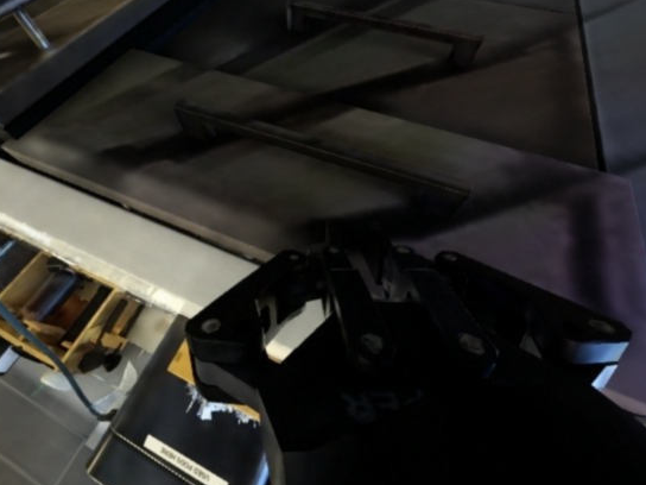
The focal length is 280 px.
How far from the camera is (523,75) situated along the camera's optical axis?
0.999ft

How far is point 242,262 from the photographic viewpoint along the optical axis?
0.179 meters

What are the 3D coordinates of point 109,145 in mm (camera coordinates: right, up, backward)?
(-174, 78, -198)

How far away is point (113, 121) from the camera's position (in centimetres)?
20.9

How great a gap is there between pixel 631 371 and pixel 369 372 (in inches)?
6.79

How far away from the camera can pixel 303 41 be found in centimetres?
31.1

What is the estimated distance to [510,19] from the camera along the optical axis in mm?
358

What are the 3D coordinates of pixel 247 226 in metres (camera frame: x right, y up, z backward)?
(-0.053, 0.012, -0.178)

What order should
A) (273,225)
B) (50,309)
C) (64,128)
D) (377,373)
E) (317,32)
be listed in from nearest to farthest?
(377,373), (273,225), (64,128), (317,32), (50,309)

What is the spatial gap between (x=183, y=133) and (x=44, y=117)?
12.6 centimetres

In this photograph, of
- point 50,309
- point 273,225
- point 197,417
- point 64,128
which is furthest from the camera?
point 50,309

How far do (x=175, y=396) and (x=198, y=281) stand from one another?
1.025ft

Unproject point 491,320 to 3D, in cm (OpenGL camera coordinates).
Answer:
(6.2, -2.9, -11.6)

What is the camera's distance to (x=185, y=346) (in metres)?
0.322

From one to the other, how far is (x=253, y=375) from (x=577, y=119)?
14.07 inches

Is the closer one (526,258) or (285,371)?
(285,371)

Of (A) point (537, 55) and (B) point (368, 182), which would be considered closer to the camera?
(B) point (368, 182)

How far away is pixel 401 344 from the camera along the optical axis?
3.27 inches

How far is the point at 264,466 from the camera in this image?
0.361 meters

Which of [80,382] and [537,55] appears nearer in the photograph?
[537,55]

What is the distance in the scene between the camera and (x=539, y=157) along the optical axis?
22.6cm

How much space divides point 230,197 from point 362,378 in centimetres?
15.2

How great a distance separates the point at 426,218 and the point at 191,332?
162mm
